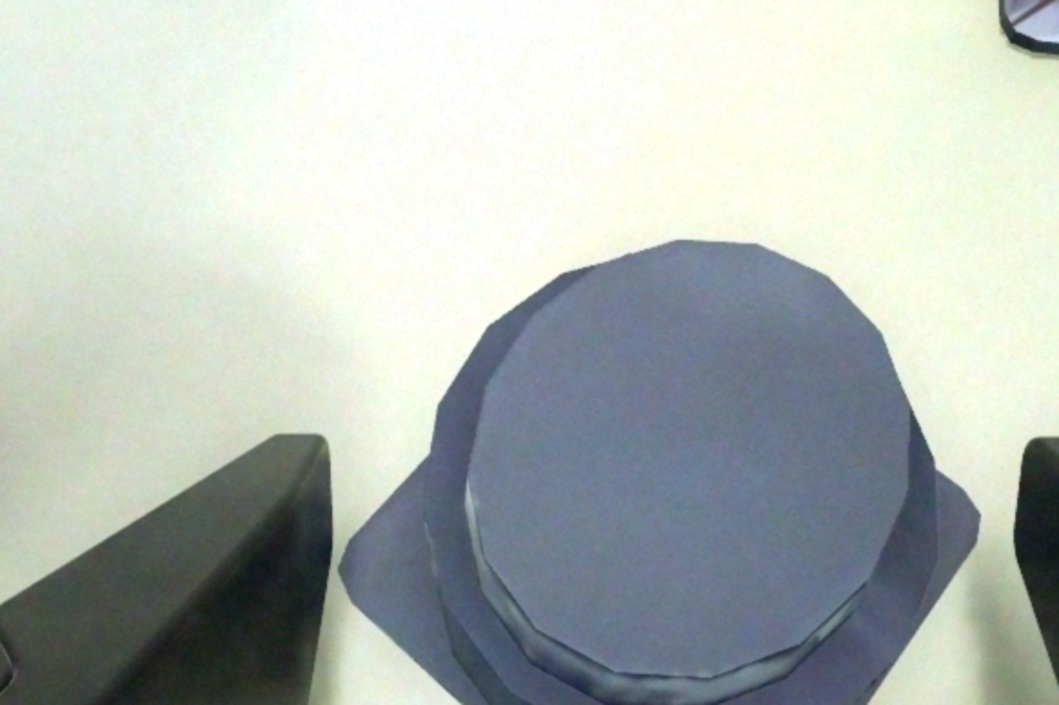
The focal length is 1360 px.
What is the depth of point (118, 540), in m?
0.082
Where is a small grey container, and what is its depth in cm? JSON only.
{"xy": [662, 558], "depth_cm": 9.4}
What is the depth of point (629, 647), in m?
0.091
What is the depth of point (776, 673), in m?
0.096
